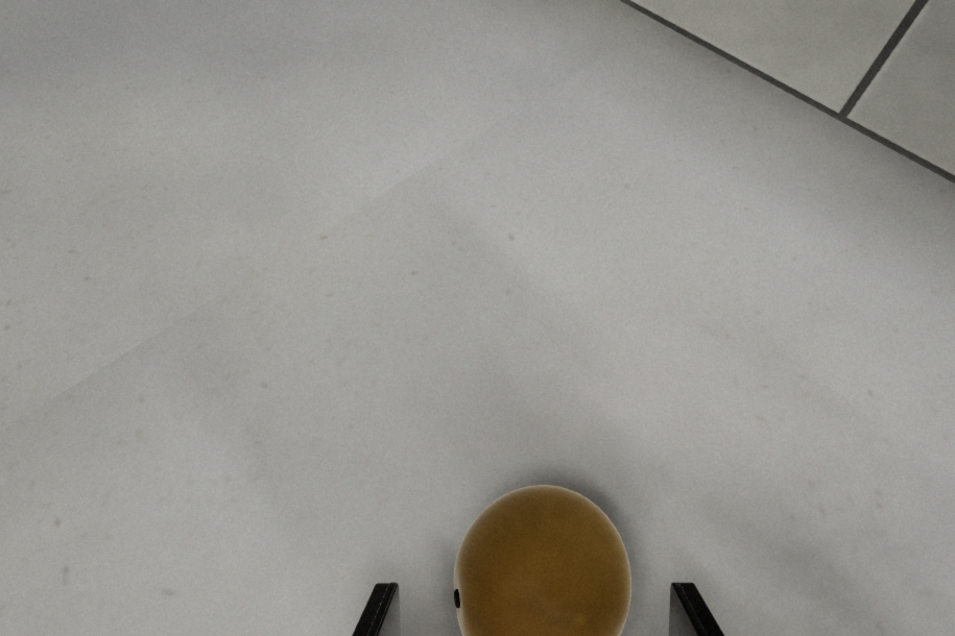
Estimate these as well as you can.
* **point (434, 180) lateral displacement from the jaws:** 5.7 centimeters to the left
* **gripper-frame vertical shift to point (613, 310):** 8.7 centimeters up
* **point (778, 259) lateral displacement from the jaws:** 13.9 centimeters to the right
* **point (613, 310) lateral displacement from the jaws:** 4.4 centimeters to the right
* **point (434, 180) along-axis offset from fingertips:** 15.1 centimeters
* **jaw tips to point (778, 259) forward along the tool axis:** 11.5 centimeters
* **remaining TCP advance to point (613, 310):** 9.7 centimeters
